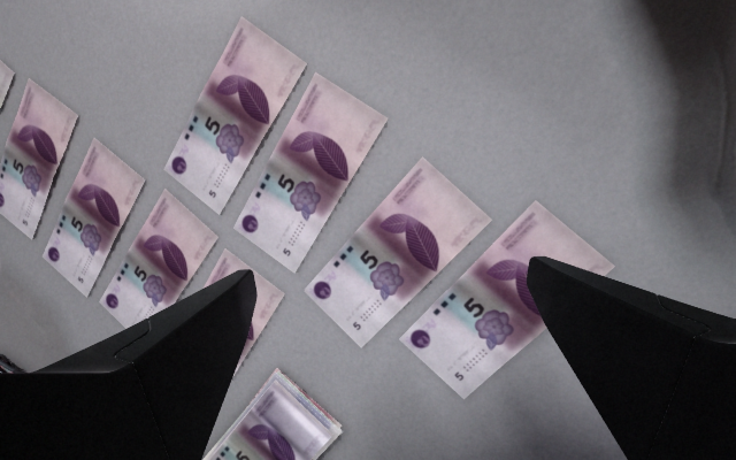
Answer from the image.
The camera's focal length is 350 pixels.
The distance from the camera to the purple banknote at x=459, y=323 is 249 millimetres.
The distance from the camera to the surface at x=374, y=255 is 257 millimetres.
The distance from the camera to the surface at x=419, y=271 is 250 millimetres.
